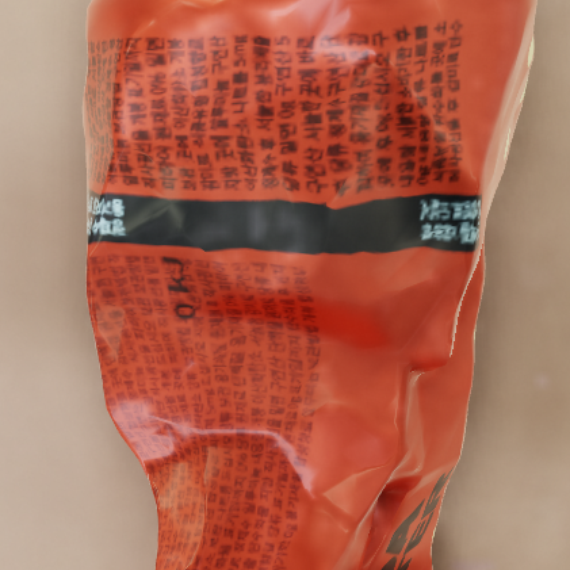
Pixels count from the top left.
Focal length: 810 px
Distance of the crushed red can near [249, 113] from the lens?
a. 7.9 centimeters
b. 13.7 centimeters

a

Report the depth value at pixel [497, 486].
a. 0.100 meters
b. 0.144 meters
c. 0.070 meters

b

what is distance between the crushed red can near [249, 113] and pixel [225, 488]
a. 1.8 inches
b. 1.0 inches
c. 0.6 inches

a

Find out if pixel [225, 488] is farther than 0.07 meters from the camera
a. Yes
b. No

a

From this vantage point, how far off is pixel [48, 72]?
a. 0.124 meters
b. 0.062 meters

a

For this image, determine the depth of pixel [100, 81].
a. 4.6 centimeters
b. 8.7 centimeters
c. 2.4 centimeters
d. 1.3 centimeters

b

